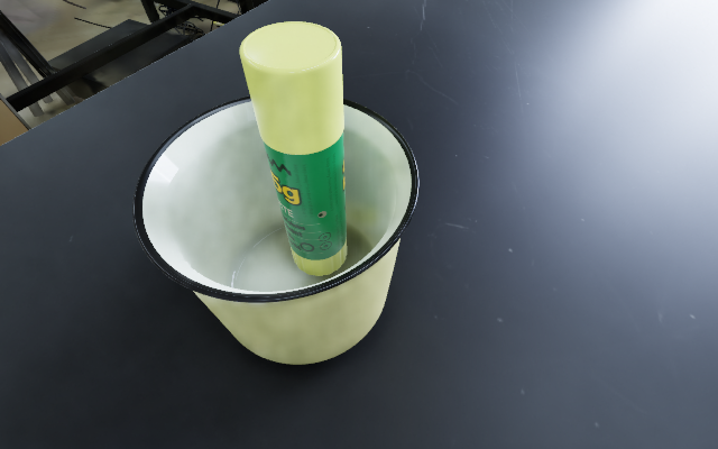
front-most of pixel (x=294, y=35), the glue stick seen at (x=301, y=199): pixel (x=294, y=35)
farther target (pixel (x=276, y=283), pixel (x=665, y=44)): pixel (x=665, y=44)
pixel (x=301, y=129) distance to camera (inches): 4.4
